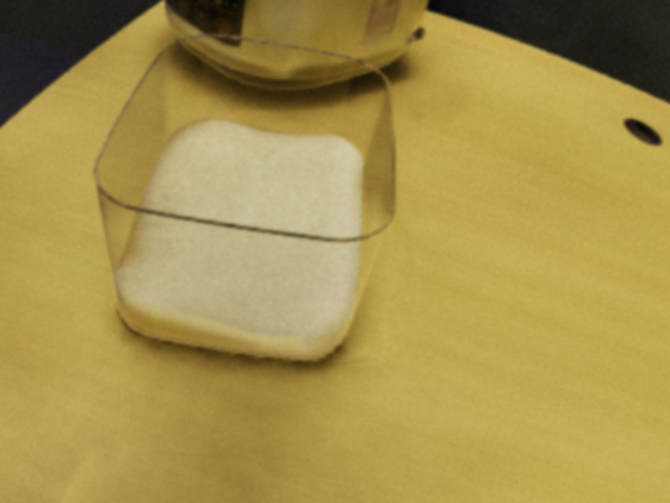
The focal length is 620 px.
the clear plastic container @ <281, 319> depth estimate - 34.5 centimeters
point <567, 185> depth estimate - 59.5 centimeters
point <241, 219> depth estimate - 41.3 centimeters
